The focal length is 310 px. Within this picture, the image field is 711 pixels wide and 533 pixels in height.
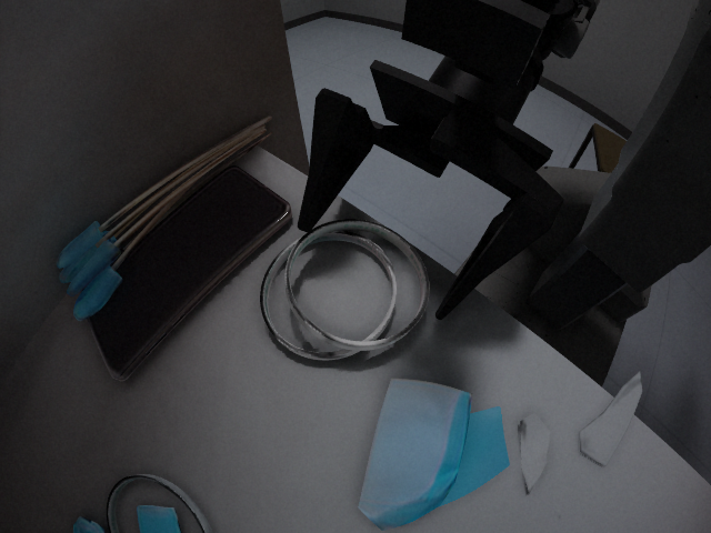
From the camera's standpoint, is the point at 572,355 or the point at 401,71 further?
the point at 572,355

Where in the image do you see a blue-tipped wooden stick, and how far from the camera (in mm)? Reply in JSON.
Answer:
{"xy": [69, 255], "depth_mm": 164}

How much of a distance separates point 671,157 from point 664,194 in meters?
0.059

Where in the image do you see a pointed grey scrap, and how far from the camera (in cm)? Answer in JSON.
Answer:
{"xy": [606, 428], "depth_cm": 13.2}

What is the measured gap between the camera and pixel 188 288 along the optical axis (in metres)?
0.180

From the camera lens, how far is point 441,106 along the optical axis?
0.140 metres

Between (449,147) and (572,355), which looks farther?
(572,355)

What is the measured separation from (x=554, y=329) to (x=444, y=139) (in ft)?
2.349

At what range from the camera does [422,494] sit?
124 mm

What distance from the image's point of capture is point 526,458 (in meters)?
0.132

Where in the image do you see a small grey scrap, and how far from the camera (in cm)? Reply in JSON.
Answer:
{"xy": [534, 458], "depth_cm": 13.1}

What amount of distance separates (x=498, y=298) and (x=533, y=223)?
0.630 metres

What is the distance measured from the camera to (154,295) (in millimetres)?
177

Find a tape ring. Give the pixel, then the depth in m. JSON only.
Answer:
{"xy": [381, 232], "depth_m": 0.198}

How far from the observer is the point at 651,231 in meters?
0.309

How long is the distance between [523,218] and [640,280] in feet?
1.563

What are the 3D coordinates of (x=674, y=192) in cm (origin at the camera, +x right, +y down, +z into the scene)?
(42.8, -9.9, 24.6)

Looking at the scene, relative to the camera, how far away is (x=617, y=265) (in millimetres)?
397

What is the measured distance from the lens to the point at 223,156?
24.2 centimetres

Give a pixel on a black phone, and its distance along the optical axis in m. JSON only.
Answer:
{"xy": [202, 221], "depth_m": 0.205}

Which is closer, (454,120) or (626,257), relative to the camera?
(454,120)

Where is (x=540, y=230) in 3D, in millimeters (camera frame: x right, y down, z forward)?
(85, -17, 124)
